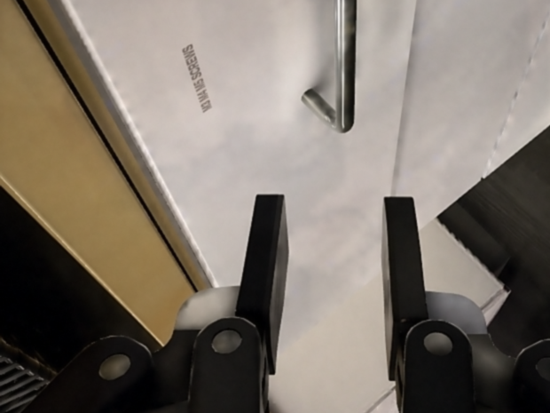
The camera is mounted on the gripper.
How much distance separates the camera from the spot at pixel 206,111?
around 9.2 inches
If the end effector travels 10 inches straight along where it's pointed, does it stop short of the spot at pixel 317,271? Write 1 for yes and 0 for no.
0
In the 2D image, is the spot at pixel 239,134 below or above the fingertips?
above
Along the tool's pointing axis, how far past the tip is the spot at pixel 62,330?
around 3.5 inches
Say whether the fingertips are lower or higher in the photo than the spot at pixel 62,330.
higher
